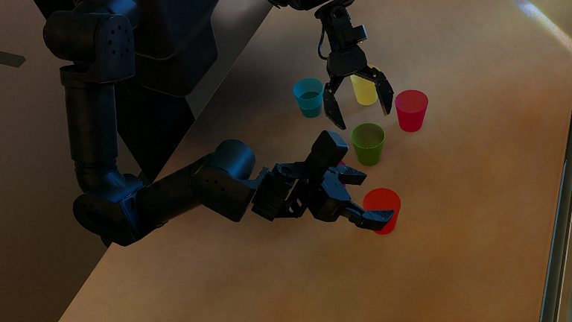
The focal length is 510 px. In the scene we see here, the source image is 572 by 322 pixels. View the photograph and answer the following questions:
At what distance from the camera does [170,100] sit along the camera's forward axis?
140.9 cm

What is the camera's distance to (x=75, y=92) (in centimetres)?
88.4

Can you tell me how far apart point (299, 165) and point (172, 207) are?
235 mm

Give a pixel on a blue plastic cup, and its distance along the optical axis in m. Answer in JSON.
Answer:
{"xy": [310, 87], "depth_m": 1.334}

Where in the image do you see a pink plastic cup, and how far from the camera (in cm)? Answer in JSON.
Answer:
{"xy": [411, 101], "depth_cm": 125.4}

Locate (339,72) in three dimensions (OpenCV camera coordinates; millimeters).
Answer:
(115, -191, 1107)

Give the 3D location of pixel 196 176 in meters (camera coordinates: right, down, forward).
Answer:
(-0.140, 0.024, 0.804)

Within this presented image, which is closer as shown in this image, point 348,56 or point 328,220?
point 328,220

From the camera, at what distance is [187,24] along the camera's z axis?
1052 mm

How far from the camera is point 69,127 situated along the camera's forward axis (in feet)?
3.01

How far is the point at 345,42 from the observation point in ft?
3.52

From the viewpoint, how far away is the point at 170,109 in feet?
4.65

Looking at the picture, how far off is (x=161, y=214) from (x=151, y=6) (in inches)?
15.05

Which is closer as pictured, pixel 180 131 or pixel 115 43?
pixel 115 43

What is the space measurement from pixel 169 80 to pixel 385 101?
0.48 metres

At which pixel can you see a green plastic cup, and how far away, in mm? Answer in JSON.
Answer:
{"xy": [372, 140], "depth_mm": 1222}

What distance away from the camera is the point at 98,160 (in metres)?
0.93

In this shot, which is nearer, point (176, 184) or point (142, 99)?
point (176, 184)

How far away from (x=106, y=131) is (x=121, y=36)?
0.17m

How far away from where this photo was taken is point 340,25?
110.2cm
